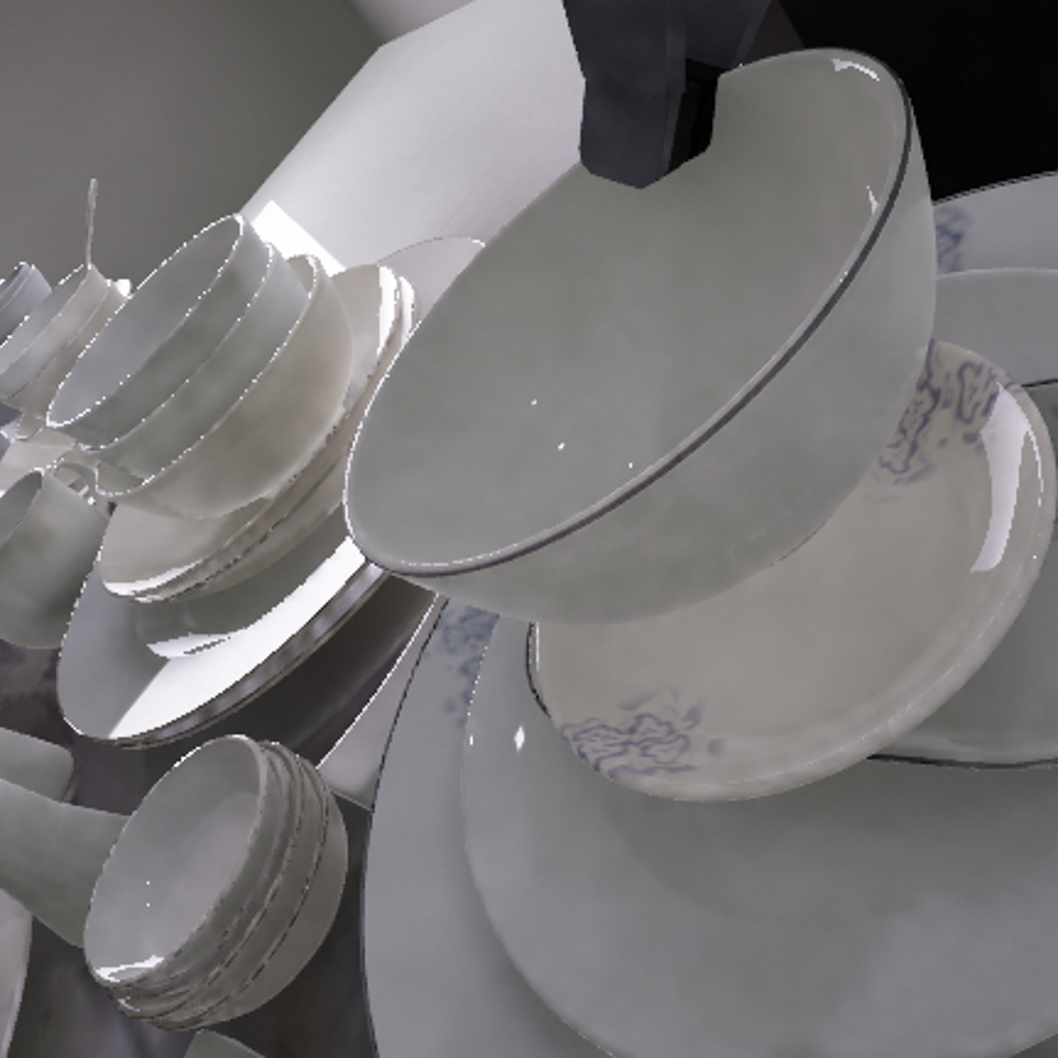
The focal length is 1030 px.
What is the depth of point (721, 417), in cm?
13.3
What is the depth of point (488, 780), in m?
0.257
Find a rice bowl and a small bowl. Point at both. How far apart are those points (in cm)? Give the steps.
Rice bowl: pixel (138, 361), depth ≈ 46.2 cm
Small bowl: pixel (145, 912), depth ≈ 30.5 cm
Gap across the image ≈ 20.0 cm
Depth gap = 46.2 − 30.5 = 15.7 cm
Total distance = √(gap across the image² + depth gap²) = √(20.0² + 15.7²) = 25.4 cm
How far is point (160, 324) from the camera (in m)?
0.465
